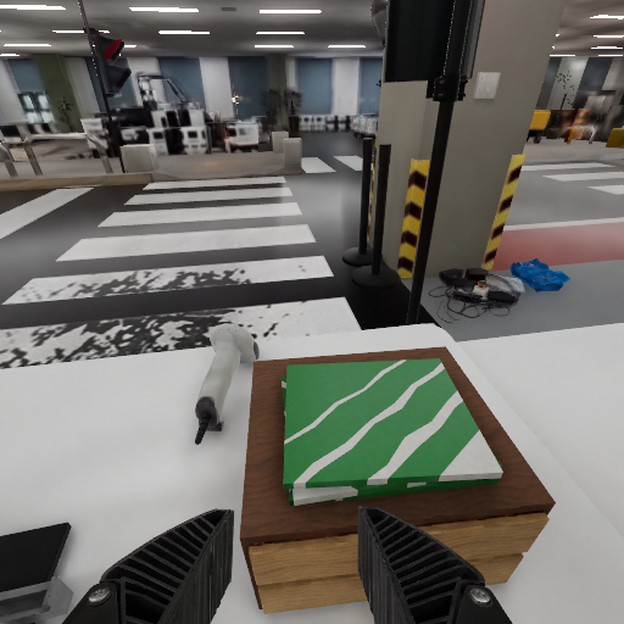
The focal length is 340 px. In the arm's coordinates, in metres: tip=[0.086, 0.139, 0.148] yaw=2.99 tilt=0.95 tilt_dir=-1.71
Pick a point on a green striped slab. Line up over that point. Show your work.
Green striped slab: at (368, 445)
Going straight down, the gripper lands: below the image
Error right in the image ≈ 0.047 m
Error up in the image ≈ 0.090 m
Image right, in the arm's axes = (cos(yaw), sin(yaw)) = (cos(2.99), sin(2.99)) = (-0.989, 0.151)
Image up, in the arm's axes = (-sin(yaw), cos(yaw)) = (-0.151, -0.989)
Move = error right * image right + error up * image up = 0.047 * (-0.989, 0.151) + 0.090 * (-0.151, -0.989) = (-0.060, -0.082) m
New position = tip + move = (0.086, 0.139) + (-0.060, -0.082) = (0.026, 0.057) m
Distance to move = sqrt((-0.060)^2 + (-0.082)^2) = 0.102 m
Lined up to begin with (within 0.02 m)? 0.102 >= 0.02, so no
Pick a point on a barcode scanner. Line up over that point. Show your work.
Barcode scanner: at (215, 391)
Going straight down, the gripper lands: below the image
Error right in the image ≈ -0.119 m
Error up in the image ≈ 0.238 m
Image right, in the arm's axes = (cos(yaw), sin(yaw)) = (cos(2.99), sin(2.99)) = (-0.989, 0.151)
Image up, in the arm's axes = (-sin(yaw), cos(yaw)) = (-0.151, -0.989)
Move = error right * image right + error up * image up = -0.119 * (-0.989, 0.151) + 0.238 * (-0.151, -0.989) = (0.082, -0.253) m
New position = tip + move = (0.086, 0.139) + (0.082, -0.253) = (0.168, -0.114) m
Distance to move = sqrt(0.082^2 + (-0.253)^2) = 0.266 m
Lined up to begin with (within 0.02 m)? 0.266 >= 0.02, so no
